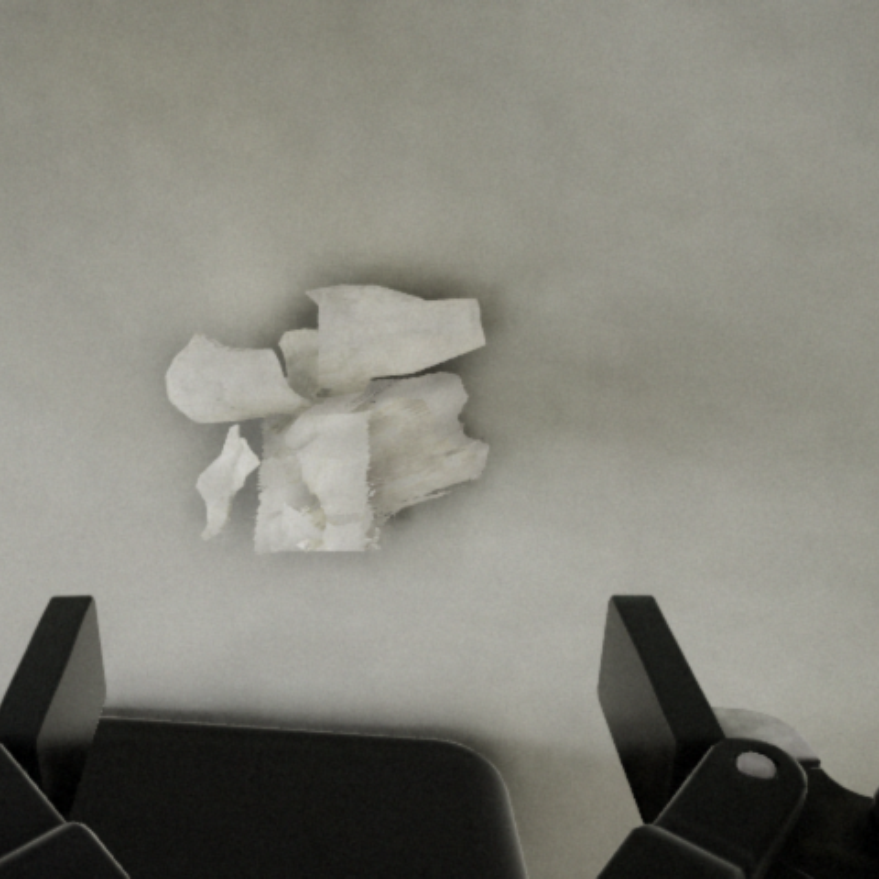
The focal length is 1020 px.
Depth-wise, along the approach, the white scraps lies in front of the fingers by 40 millimeters.
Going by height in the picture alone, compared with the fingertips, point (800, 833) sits lower.
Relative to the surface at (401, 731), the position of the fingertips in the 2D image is higher.
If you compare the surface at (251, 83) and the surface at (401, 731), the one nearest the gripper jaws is the surface at (251, 83).
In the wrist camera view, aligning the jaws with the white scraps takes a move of 0 millimeters left and 5 millimeters up.
